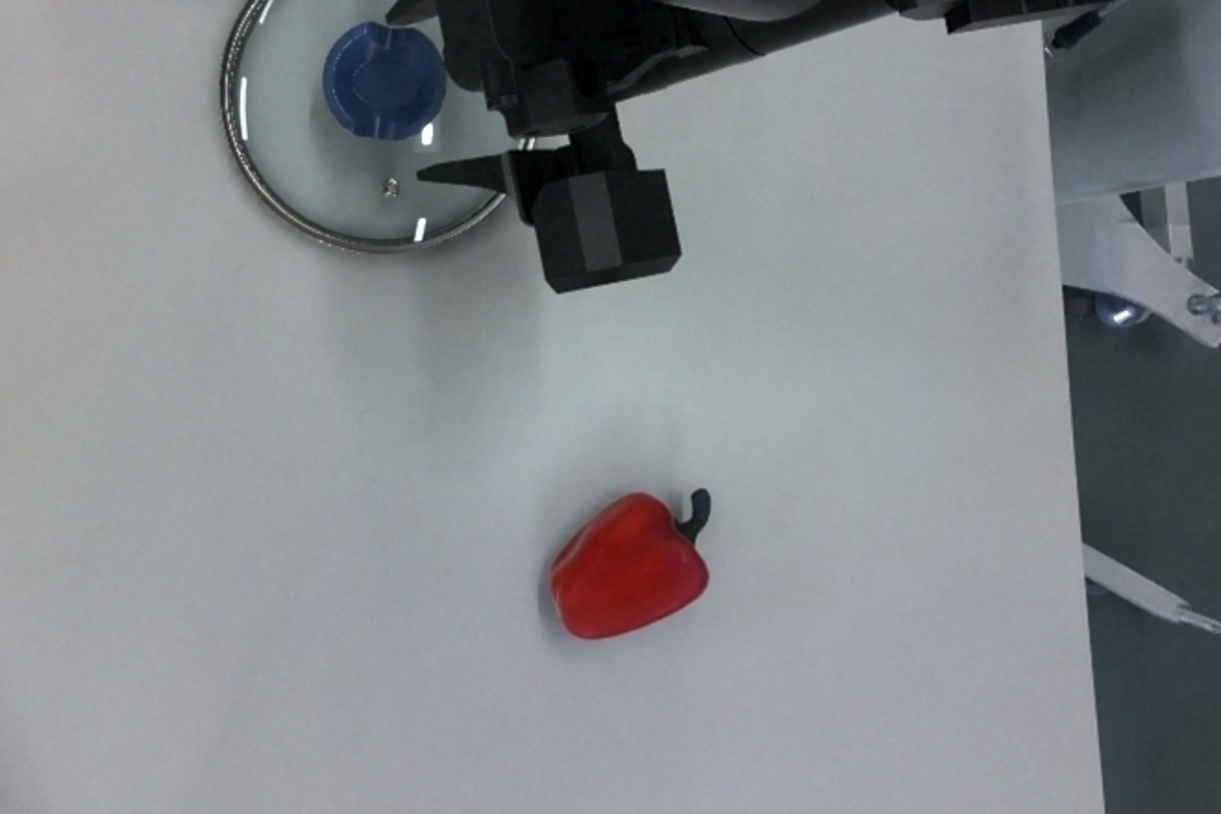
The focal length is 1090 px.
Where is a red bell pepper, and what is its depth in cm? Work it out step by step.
Position in the image: (622, 589)
Edge pixels: (549, 589), (695, 540)
Apparent size = √((695 − 549)² + (589 − 540)²) = 154 px
Real size ≈ 7.8 cm
Depth = focal length × real size / apparent size = 1090 × 7.8 / 154 = 55.2 cm
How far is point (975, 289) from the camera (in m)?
0.608
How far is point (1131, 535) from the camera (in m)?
1.391
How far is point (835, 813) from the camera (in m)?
0.593
